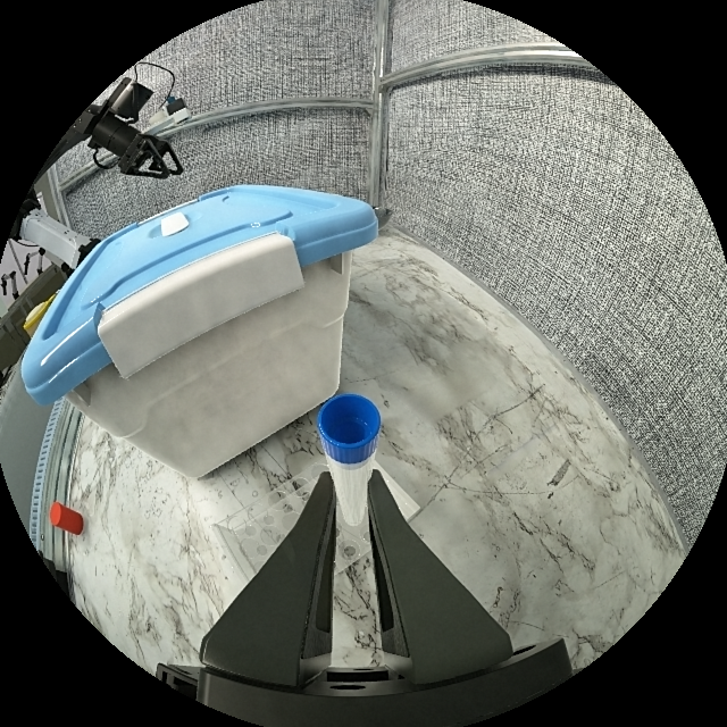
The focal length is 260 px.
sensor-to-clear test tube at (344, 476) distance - 7.2 centimeters.
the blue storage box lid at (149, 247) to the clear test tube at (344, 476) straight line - 19.4 centimeters.
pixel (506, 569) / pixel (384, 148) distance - 98.7 centimeters.
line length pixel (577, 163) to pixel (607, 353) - 29.1 centimeters.
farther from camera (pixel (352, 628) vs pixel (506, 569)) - Pixel (506, 569).
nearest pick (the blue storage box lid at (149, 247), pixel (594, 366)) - The blue storage box lid at (149, 247).
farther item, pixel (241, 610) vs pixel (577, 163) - Pixel (577, 163).
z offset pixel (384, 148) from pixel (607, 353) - 36.1 centimeters.
